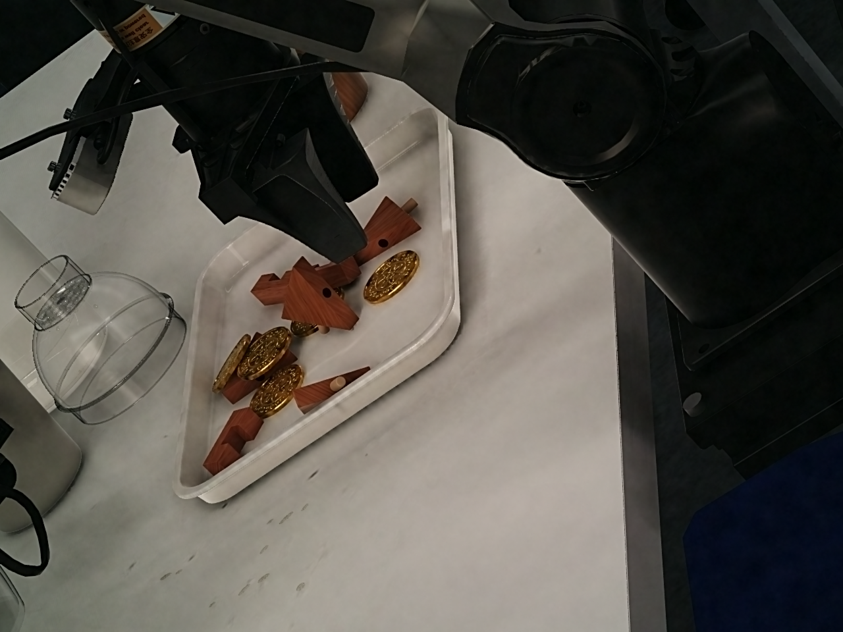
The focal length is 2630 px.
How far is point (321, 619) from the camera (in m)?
1.138
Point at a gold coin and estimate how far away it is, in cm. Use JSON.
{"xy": [285, 378], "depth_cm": 131.8}
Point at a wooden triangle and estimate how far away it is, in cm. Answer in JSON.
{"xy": [308, 303], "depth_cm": 131.4}
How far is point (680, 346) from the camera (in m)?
1.064
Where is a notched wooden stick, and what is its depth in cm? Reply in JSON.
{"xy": [221, 457], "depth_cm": 128.2}
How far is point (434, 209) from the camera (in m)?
1.348
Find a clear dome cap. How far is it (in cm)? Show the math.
Position in the image: (108, 328)
Edge pixels: (57, 256), (141, 398)
Size in the image = sqrt((141 - 57)^2 + (398 - 256)^2) = 165 px
True size ≈ 9.3 cm
Depth = focal length * true size / size in the image = 2630 * 9.3 / 165 = 148.2 cm
